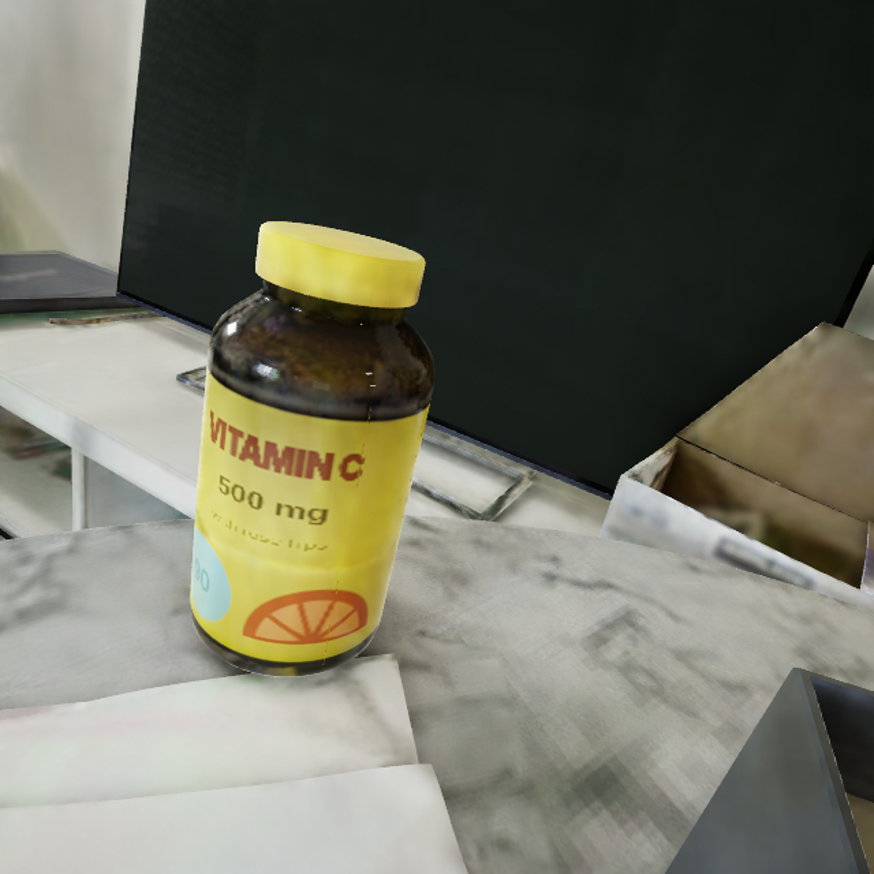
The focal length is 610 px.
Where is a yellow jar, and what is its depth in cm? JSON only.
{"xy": [303, 470], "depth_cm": 19.6}
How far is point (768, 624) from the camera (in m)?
0.346
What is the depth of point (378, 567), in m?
0.232
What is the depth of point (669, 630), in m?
0.320
